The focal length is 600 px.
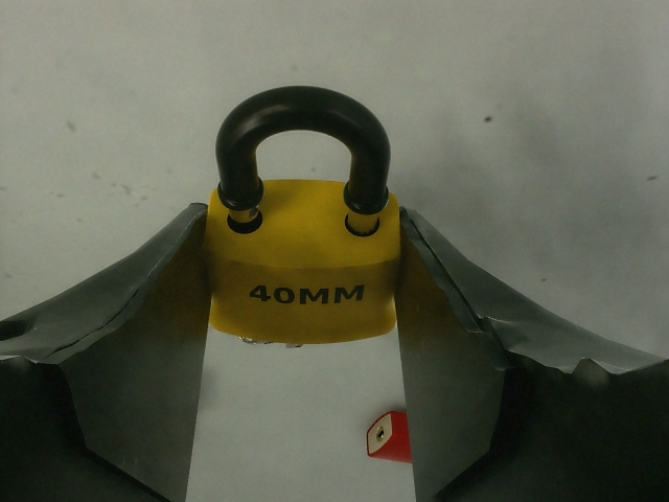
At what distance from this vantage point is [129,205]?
0.210 metres

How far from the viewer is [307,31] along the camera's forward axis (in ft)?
0.531

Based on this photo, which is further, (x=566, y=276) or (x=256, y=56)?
(x=566, y=276)

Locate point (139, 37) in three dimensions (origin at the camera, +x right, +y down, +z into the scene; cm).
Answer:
(-5.2, -5.7, 16.2)

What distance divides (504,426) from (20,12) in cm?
15.5

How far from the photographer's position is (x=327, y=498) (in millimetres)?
447

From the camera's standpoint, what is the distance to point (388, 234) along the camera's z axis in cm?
13.4

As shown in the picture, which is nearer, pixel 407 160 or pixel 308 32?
pixel 308 32

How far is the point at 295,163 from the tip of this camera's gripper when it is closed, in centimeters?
5.7

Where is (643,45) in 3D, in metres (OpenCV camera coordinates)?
(0.086, -0.057, 0.167)

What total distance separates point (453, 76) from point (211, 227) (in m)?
0.086

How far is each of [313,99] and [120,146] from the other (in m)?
0.109

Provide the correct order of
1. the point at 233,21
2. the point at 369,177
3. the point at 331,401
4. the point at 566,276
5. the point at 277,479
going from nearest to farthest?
the point at 369,177 → the point at 233,21 → the point at 566,276 → the point at 331,401 → the point at 277,479

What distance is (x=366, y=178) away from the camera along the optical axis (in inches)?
4.58

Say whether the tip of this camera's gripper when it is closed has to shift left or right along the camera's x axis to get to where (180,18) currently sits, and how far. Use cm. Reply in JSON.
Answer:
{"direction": "left", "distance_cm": 3.3}

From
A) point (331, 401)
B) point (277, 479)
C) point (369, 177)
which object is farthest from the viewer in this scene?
point (277, 479)

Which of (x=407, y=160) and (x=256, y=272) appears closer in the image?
(x=256, y=272)

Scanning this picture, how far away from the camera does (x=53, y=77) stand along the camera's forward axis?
0.171 meters

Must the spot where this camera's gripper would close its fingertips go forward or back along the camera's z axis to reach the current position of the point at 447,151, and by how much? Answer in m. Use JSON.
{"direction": "forward", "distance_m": 0.052}

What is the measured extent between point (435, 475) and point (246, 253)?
0.058m

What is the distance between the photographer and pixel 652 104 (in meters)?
0.182

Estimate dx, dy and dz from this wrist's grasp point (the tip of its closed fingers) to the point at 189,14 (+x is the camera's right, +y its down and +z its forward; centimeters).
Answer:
(-3.1, -4.9, 1.4)

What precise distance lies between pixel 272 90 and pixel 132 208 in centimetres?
12.4

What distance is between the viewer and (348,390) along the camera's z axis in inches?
12.53

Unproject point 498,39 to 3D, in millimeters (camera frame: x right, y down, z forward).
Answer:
(45, -58, 165)

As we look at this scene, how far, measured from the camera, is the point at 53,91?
6.86 inches

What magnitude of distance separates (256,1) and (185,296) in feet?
0.270
